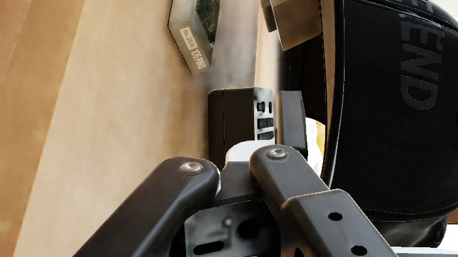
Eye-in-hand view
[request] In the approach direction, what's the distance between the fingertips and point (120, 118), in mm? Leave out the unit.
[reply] 9
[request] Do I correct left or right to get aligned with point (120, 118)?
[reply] left
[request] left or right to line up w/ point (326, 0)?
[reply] left
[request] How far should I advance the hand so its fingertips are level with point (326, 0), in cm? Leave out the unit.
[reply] 5.4
